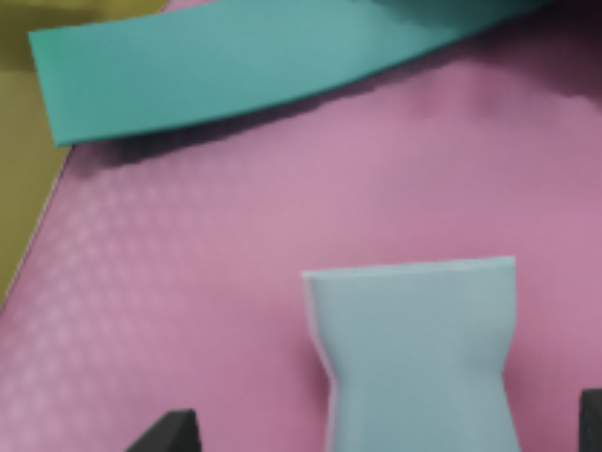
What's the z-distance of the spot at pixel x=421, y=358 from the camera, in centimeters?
Around 12.3cm
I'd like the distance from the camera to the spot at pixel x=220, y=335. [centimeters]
Around 15.3cm
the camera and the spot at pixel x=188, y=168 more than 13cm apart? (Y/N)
Y
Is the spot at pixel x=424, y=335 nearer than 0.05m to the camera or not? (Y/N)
N
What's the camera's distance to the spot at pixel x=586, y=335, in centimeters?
Around 14.3cm
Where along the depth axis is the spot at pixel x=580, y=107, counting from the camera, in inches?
Around 6.5in
